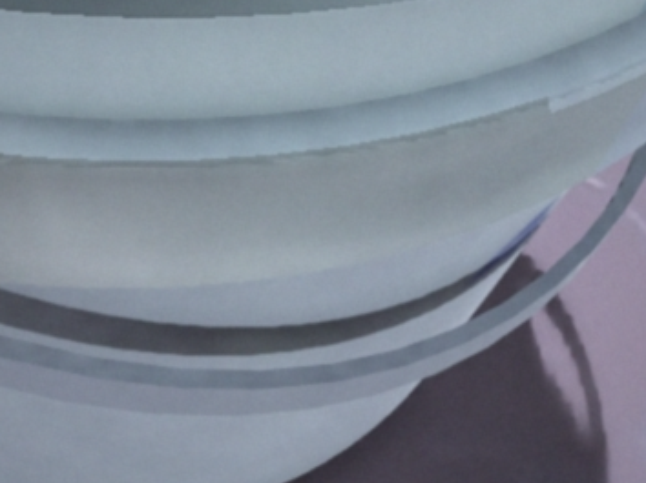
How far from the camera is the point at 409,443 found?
25.9 cm

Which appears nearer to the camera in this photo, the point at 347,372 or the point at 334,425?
the point at 347,372

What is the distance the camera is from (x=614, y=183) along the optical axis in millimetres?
299

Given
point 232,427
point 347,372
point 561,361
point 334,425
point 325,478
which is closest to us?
point 347,372

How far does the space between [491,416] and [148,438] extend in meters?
0.10

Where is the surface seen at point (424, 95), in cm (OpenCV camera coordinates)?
(0.9, -1.3, 10.8)

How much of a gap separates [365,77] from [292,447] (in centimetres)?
12.8

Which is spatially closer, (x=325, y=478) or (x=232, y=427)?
(x=232, y=427)

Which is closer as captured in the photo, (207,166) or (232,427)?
(207,166)

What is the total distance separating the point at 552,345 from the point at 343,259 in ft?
0.53

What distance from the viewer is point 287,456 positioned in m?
0.23

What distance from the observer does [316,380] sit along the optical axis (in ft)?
0.49

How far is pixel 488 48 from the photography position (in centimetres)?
10.7

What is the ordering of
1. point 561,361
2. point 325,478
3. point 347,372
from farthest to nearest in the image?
point 561,361
point 325,478
point 347,372

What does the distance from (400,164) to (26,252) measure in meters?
0.04

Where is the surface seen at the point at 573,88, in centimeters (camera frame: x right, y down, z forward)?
(2.3, -1.4, 11.2)

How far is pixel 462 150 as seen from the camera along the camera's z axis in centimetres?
11.1

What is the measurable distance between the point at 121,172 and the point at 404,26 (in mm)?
26

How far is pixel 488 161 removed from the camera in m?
0.12

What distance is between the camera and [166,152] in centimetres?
10.2

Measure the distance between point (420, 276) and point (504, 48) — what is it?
0.06 metres

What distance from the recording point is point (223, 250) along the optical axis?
11.5cm

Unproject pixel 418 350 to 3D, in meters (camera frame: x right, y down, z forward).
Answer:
(0.012, 0.014, 0.161)
